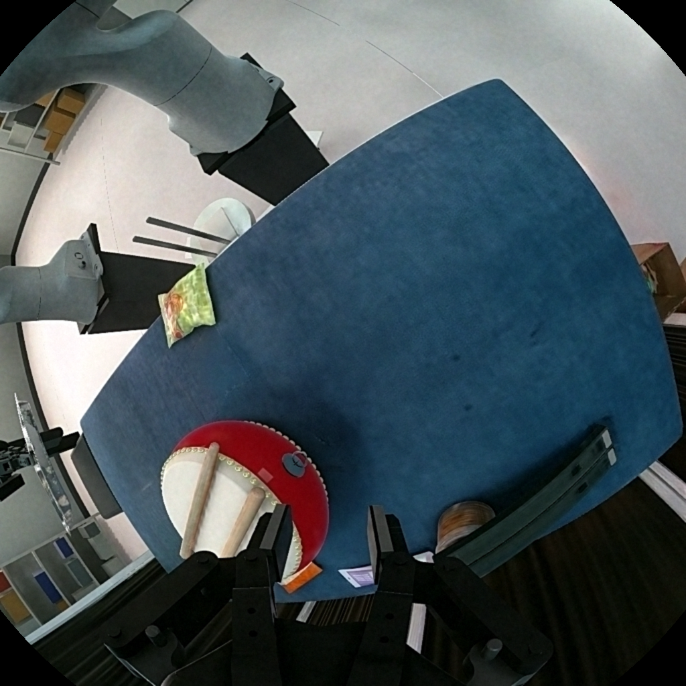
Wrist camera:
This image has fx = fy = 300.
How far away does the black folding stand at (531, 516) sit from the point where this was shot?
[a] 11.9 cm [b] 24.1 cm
b
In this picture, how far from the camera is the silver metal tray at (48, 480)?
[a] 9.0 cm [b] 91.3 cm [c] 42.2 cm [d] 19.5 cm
d
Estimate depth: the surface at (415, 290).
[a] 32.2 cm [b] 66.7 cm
a
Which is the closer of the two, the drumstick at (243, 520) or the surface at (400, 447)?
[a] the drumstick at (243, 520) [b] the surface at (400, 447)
a
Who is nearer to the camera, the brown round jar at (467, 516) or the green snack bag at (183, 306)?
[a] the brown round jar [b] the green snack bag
a
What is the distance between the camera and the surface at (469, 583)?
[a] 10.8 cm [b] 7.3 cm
b
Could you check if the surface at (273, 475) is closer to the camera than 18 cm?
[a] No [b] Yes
a
